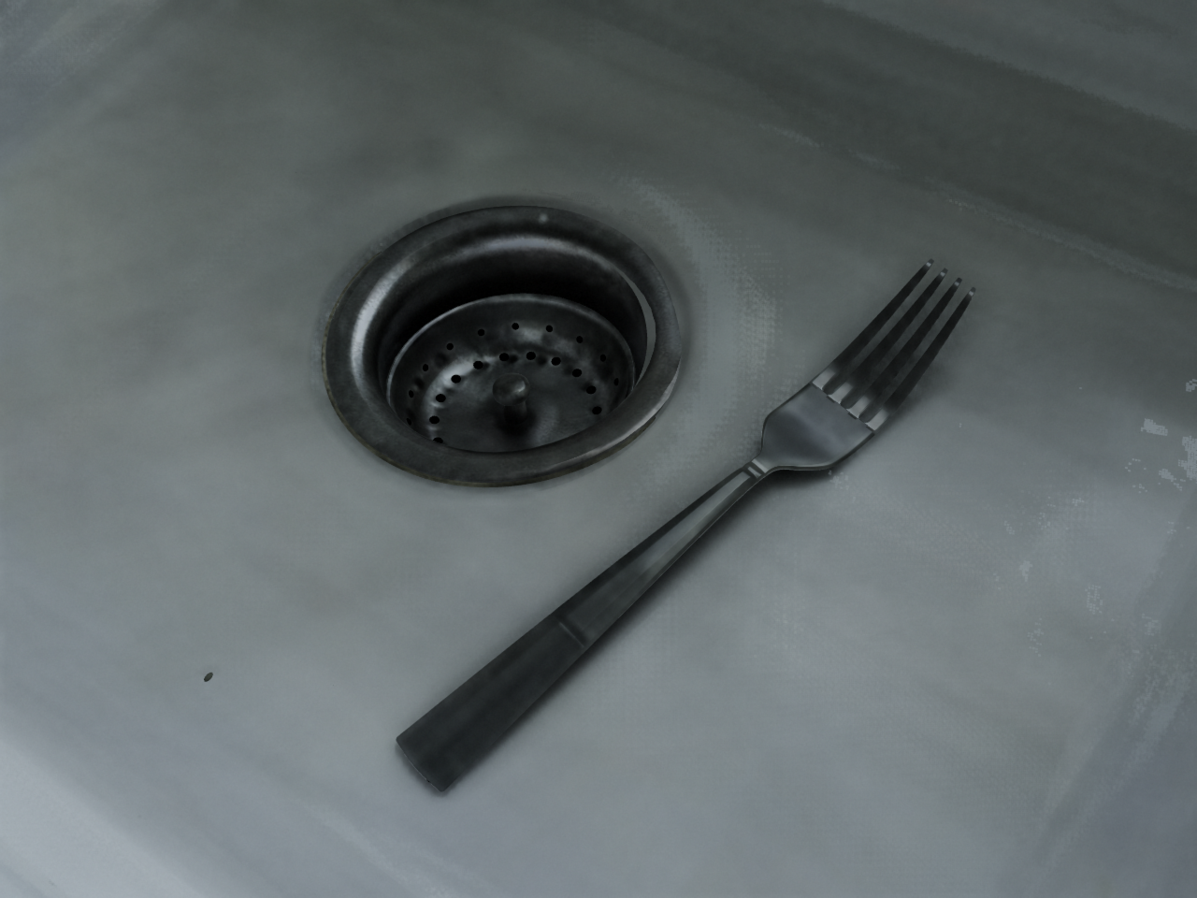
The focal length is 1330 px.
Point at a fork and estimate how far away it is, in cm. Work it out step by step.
Pixel: (501, 683)
Opposite edges: (422, 777), (943, 310)
Size in pixels = √((943 - 422)² + (777 - 310)²) = 700 px
True size ≈ 19.4 cm
Depth = focal length · true size / size in pixels = 1330 · 19.4 / 700 = 36.9 cm
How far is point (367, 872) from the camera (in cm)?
31.5
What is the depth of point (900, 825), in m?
0.316
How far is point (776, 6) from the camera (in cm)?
45.1
